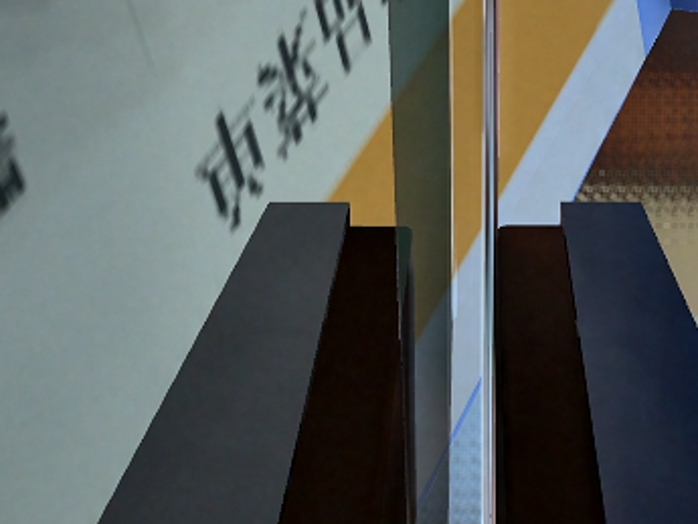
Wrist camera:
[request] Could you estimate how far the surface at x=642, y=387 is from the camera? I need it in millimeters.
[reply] approximately 62 mm
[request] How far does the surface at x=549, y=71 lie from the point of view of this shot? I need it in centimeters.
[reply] approximately 30.1 cm
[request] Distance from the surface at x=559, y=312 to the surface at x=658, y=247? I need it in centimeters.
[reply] approximately 0.8 cm
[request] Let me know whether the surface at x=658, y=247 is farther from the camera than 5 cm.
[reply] yes
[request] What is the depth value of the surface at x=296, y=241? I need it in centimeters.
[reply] approximately 7.8 cm
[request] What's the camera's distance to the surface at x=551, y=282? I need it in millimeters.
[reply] approximately 74 mm
